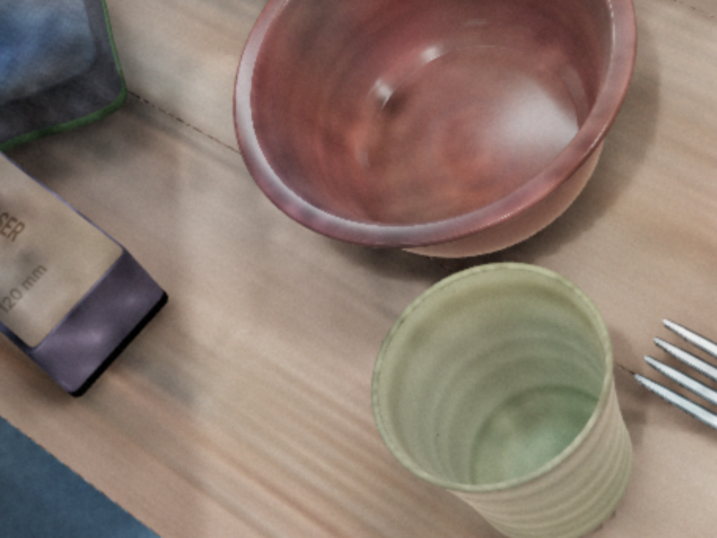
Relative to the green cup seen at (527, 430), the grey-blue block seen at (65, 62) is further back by 0.13 metres.
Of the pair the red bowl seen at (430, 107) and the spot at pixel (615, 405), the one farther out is the red bowl seen at (430, 107).
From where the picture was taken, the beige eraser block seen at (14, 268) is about 0.73 metres away.
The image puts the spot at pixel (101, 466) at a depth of 0.72 metres.
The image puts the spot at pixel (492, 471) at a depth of 0.65 metres.
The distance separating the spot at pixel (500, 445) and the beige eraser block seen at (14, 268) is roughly 0.21 metres.
